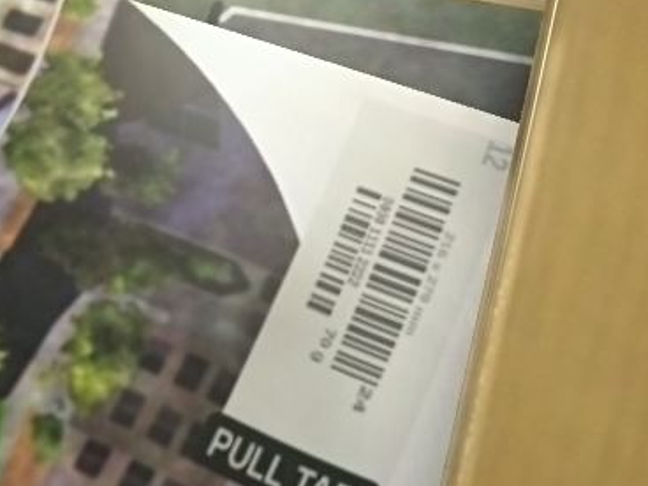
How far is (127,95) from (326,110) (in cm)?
4.2

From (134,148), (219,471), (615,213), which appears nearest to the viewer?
(615,213)

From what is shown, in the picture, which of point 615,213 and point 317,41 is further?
point 317,41

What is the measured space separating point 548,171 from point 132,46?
100 mm

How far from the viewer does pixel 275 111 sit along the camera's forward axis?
0.244 meters

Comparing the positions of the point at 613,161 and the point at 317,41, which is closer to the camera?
the point at 613,161

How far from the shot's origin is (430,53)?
250mm

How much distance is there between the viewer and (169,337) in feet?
0.743

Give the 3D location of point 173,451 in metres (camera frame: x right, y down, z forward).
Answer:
(-0.027, 0.038, 0.217)

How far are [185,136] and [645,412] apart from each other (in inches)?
4.32

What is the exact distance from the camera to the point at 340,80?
0.803 feet

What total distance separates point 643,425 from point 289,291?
0.244 feet

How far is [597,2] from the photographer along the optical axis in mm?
211

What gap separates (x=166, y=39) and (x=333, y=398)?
0.087 meters

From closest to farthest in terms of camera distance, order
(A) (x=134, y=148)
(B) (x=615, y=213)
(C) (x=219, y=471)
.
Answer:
(B) (x=615, y=213), (C) (x=219, y=471), (A) (x=134, y=148)

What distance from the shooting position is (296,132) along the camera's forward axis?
0.241 m

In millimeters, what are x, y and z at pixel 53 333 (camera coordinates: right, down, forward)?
(-52, 17, 229)

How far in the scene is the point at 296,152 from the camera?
0.239m

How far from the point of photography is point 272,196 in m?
0.236

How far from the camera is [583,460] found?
0.588 feet

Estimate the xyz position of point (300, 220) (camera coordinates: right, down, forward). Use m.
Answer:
(-0.005, -0.004, 0.233)

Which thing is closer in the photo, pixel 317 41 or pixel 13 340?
pixel 13 340

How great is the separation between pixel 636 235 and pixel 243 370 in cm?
7.6
